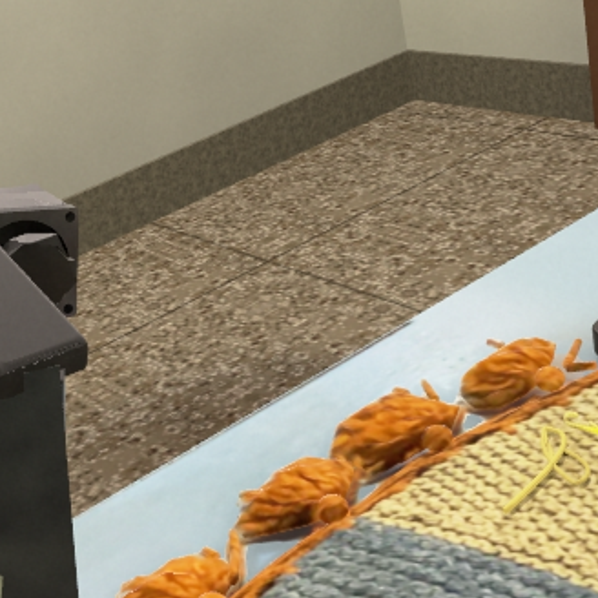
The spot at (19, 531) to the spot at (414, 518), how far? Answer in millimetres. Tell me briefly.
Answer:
About 225 millimeters apart.
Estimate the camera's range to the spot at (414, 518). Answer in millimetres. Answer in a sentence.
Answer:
It's 338 millimeters away.
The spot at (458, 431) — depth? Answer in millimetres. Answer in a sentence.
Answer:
It's 383 millimeters away.
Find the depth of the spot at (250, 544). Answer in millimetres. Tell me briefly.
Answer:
349 millimeters.
